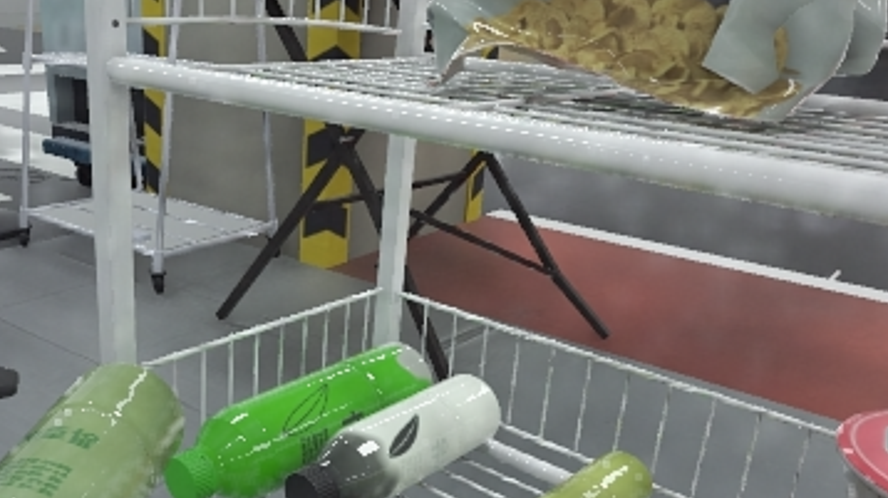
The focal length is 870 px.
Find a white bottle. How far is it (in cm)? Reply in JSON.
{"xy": [408, 457], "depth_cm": 54.4}
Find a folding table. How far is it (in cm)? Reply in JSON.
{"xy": [537, 239], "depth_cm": 189.2}
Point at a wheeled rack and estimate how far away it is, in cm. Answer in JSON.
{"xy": [179, 229], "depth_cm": 218.7}
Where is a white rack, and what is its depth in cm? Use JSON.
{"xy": [477, 127], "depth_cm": 29.5}
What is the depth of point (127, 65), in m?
0.417
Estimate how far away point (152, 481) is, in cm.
33.7
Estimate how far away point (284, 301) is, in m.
1.987
